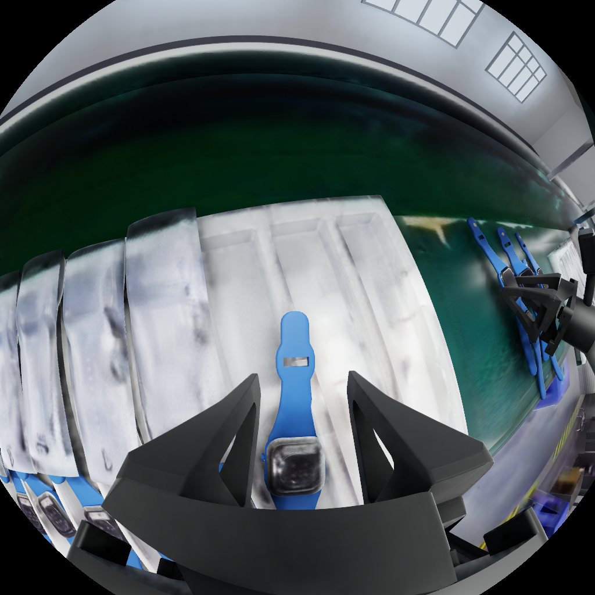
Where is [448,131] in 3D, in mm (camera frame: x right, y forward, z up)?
(374, 410, 409)

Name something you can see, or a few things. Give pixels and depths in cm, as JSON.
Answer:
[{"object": "blue strap watch", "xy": [290, 432], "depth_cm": 14.3}, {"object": "whitish packaging", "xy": [164, 270], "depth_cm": 13.6}]

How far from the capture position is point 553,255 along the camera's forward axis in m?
0.341

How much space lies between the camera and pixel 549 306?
157 millimetres

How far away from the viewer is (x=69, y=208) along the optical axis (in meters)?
0.175

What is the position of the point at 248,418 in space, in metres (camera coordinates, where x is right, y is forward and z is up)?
(-0.022, 0.096, -0.054)

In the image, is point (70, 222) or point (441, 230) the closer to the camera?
point (70, 222)

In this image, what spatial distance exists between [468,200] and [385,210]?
0.791 feet

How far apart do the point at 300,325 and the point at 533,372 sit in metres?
0.355

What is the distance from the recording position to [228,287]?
0.176 metres

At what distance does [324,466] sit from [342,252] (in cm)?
16.1

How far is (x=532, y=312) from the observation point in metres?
0.274

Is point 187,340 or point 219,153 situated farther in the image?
point 219,153

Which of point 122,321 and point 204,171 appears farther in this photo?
point 204,171

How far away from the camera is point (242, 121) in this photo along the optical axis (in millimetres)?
259

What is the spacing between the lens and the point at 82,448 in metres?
0.109

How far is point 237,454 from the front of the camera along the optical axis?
0.084 meters

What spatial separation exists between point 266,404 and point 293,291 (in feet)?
0.282
